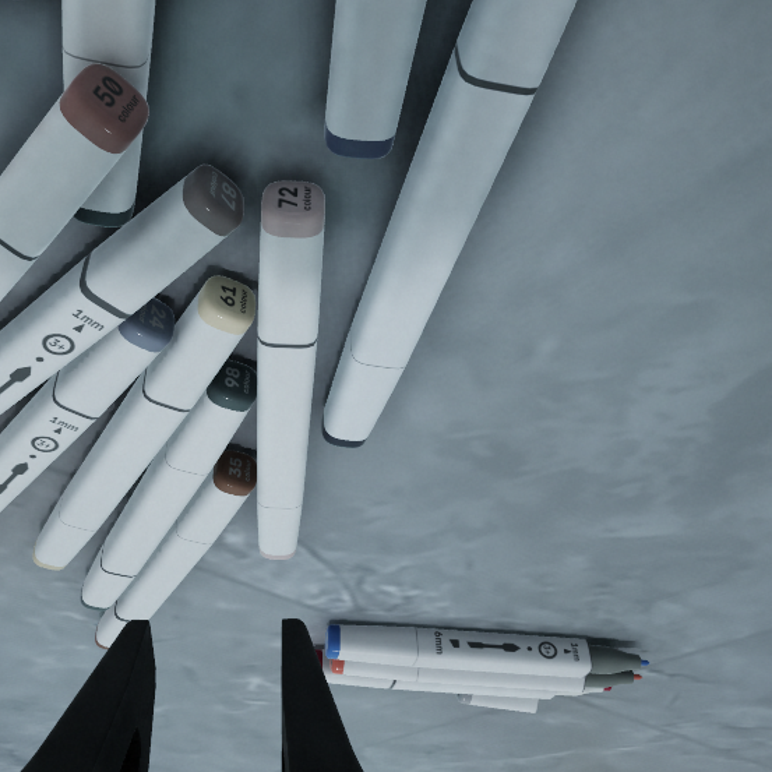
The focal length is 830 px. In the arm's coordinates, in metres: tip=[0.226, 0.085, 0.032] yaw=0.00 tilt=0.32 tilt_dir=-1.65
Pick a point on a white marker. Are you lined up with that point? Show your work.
White marker: pixel (408, 279)
Going straight down, the gripper lands at: (248, 241)
Error right in the picture ~ 0.035 m
Error up in the picture ~ 0.004 m
Picture right, in the arm's axes = (cos(yaw), sin(yaw)) = (cos(0.00), sin(0.00)) = (1.000, 0.000)
Picture up, in the arm's axes = (-sin(yaw), cos(yaw)) = (0.000, 1.000)
Move = error right * picture right + error up * picture up = 0.035 * (1.000, 0.000) + 0.004 * (0.000, 1.000) = (0.035, 0.004) m
Goal = tip + move = (0.226, 0.085) + (0.035, 0.004) = (0.261, 0.089) m
Distance to move = sqrt(0.035**2 + 0.004**2) = 0.035 m
Lined up (within 0.02 m)? 0.035 >= 0.02, so no
